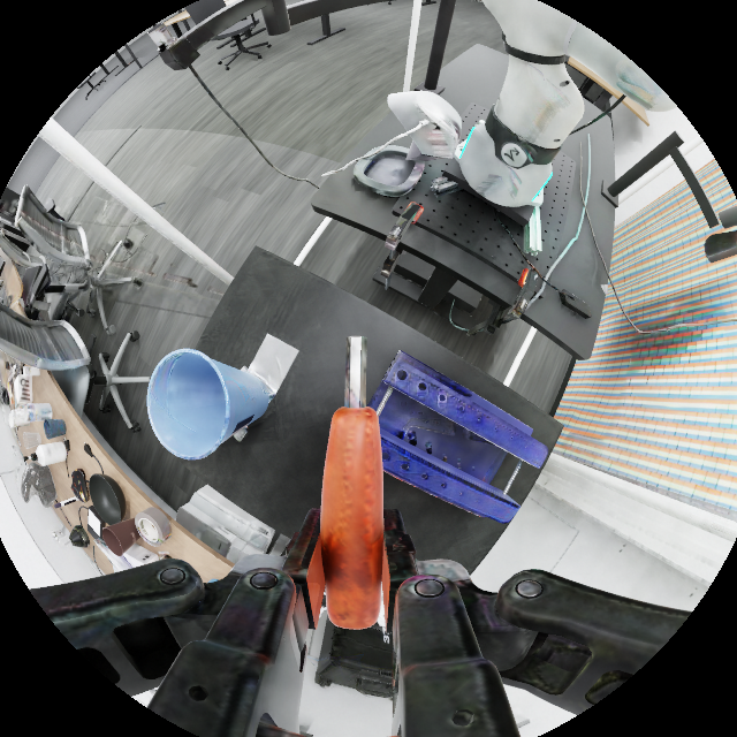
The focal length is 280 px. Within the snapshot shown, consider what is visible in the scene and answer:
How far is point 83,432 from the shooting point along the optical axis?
563 millimetres

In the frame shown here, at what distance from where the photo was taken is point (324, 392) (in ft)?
1.068

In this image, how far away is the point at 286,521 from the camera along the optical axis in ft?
1.040

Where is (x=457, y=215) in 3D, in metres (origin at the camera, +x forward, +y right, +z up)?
(0.416, 0.154, 0.263)

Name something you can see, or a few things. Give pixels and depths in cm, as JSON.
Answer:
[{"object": "chair", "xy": [76, 257], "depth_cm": 83.7}, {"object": "large blue cup", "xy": [187, 380], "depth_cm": 23.7}, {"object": "blue tool holder", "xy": [462, 440], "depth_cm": 32.1}, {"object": "black bowl", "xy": [104, 504], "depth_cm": 52.8}, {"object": "orange handled screwdriver", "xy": [352, 582], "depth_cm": 6.4}]

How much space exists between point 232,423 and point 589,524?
128.7 cm

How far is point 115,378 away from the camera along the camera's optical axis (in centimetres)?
111.8

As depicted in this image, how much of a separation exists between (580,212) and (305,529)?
731 mm

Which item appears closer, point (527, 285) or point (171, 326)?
point (527, 285)

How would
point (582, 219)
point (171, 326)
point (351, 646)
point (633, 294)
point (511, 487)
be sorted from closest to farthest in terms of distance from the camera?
point (511, 487)
point (582, 219)
point (351, 646)
point (633, 294)
point (171, 326)

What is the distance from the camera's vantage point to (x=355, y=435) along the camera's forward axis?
0.066 metres

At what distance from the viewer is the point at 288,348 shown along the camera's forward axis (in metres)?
0.327

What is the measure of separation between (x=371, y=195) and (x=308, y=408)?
380 millimetres

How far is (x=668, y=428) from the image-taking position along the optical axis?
49.6cm

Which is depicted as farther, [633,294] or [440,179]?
[633,294]

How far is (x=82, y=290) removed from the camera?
36.17 inches

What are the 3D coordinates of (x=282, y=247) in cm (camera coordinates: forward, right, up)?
(132.7, -45.1, 63.9)

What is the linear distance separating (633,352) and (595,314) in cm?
74.7
